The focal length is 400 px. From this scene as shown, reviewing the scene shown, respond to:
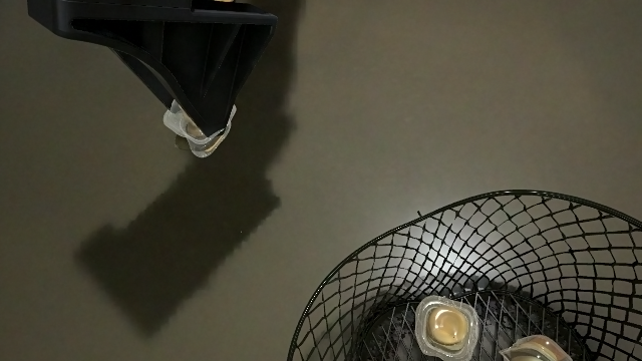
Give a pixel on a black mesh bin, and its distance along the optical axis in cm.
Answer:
(398, 311), 28.8 cm

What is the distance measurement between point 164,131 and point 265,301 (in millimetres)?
202

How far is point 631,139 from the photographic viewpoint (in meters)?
0.318

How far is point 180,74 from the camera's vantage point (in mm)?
190

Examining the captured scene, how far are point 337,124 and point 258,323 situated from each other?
184 millimetres

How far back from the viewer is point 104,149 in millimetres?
399

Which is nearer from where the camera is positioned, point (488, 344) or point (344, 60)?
point (488, 344)

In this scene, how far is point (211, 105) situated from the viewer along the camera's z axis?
219 mm

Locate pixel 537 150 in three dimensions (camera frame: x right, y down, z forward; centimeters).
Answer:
(17.7, -2.4, 32.7)

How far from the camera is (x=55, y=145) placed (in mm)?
411

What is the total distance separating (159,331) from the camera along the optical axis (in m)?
0.313

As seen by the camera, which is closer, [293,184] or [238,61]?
[238,61]

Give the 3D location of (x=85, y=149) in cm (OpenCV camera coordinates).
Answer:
(-23.8, -3.1, 40.3)

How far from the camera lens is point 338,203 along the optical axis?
335 mm

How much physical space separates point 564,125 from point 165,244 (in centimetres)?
35.3

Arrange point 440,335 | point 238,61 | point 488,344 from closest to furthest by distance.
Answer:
1. point 238,61
2. point 440,335
3. point 488,344

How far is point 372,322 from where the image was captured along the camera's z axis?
0.286 m

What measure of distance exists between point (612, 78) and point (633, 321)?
0.665 ft
